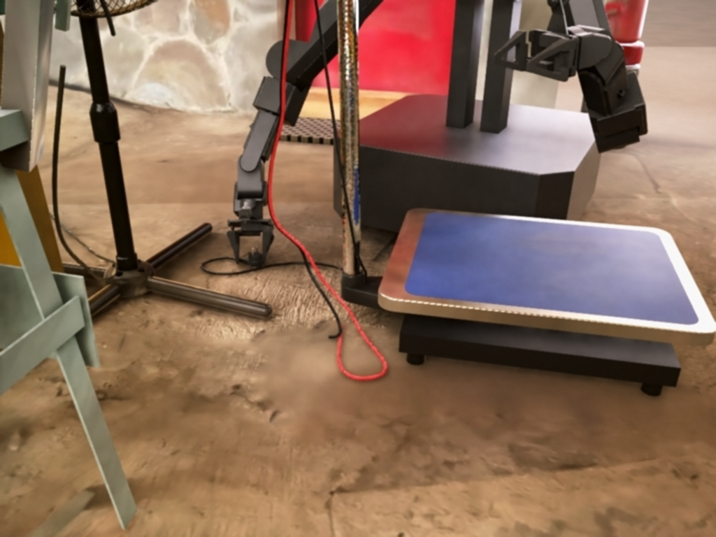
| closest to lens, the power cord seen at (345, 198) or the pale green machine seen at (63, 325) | The pale green machine |
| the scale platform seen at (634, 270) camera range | 1.2 m |
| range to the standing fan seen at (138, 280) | 1.4 m |
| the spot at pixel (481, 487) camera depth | 1.0 m |
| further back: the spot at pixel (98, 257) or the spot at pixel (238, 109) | The spot at pixel (238, 109) |
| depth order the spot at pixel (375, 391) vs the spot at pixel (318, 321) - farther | The spot at pixel (318, 321) |
